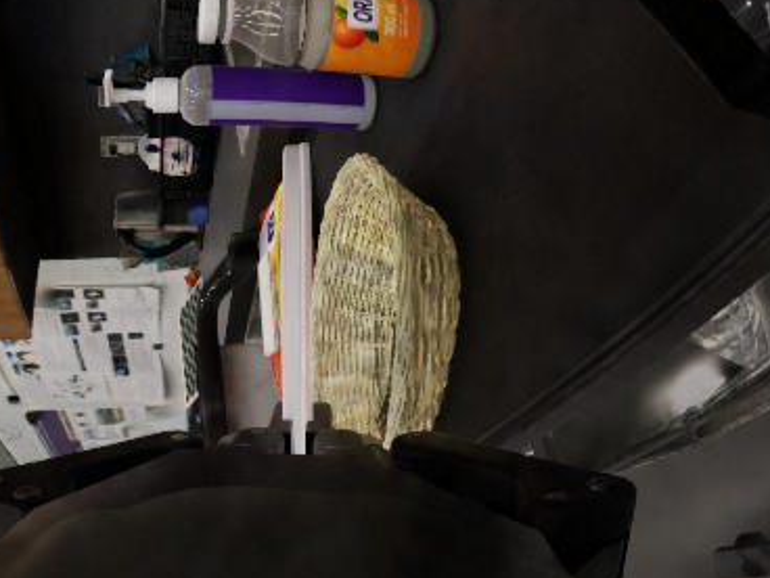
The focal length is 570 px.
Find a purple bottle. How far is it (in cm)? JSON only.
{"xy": [222, 86], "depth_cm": 39.5}
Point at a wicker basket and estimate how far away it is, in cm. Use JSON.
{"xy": [429, 243], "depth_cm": 30.1}
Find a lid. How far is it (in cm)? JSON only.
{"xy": [302, 281], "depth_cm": 14.7}
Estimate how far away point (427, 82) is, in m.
0.350
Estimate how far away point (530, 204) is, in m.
0.258
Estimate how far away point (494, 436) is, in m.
0.288
